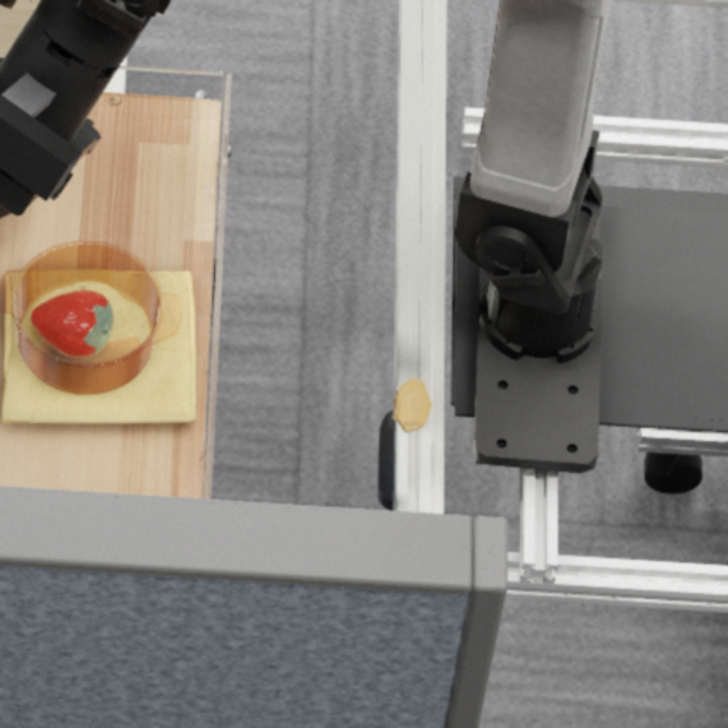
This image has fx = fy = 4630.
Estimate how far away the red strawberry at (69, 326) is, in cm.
266.4
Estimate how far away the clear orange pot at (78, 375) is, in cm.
265.4
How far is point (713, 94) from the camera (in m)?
3.554
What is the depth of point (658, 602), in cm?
263.1
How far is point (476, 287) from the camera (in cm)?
270.0
